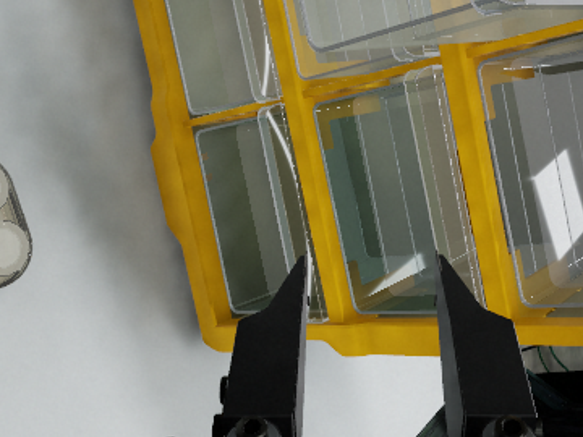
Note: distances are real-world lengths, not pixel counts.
What's the spatial distance between the point at (x=485, y=256) and the point at (x=523, y=324)? -> 0.034 m
Which of the point at (x=523, y=324) or the point at (x=520, y=415) is the shorter distance from the camera? -> The point at (x=520, y=415)
delta depth the point at (x=324, y=196) vs the point at (x=512, y=431)? -> 0.272 m
Of the point at (x=310, y=122) and the point at (x=485, y=256), which one is farther from the camera? -> The point at (x=310, y=122)
How far are the point at (x=520, y=415) and the point at (x=310, y=122) from each other? -> 0.277 m
What's the distance to the point at (x=556, y=335) from the camera position? -> 0.315 m
